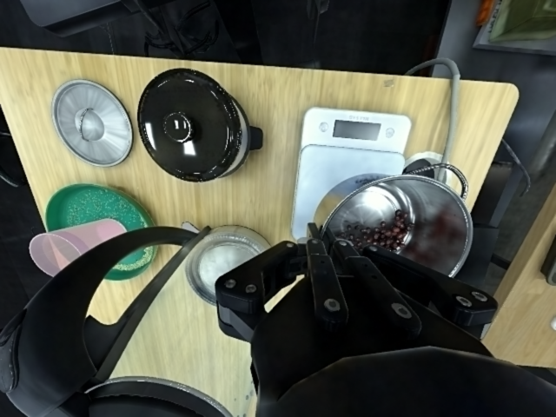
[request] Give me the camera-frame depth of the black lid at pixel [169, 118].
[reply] around 7.1 in
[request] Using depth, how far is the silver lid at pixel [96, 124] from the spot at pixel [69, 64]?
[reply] around 3.2 in
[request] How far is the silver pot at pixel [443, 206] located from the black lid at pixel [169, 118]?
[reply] around 10.6 in
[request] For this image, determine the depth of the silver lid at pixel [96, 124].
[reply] around 10.5 in
